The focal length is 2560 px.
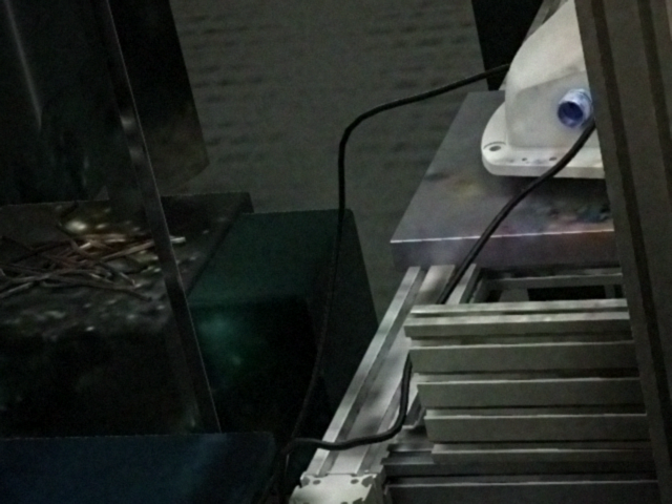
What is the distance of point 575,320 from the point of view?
1532mm

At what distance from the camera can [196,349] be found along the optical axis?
9.095ft

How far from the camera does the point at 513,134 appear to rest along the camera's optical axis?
1.872 meters

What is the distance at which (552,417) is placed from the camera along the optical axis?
1571 millimetres

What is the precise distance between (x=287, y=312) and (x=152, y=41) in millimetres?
365

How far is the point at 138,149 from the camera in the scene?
2.661 metres

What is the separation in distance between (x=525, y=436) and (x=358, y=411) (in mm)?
161

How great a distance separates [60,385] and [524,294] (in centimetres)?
70.6

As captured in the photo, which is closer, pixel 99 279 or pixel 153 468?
pixel 153 468

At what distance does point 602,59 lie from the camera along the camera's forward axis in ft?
4.672

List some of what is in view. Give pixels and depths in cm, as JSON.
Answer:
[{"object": "black cord", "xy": [315, 443], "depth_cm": 162.4}]

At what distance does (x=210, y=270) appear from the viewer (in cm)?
298.8

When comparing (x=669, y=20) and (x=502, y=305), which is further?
(x=502, y=305)

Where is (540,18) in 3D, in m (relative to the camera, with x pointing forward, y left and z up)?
(2.227, -0.177, 0.203)

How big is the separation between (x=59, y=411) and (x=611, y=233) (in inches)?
50.19

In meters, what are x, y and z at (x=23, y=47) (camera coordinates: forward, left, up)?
(2.488, 0.303, 0.198)

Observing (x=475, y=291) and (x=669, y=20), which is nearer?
(x=669, y=20)

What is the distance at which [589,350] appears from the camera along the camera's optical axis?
1539 mm
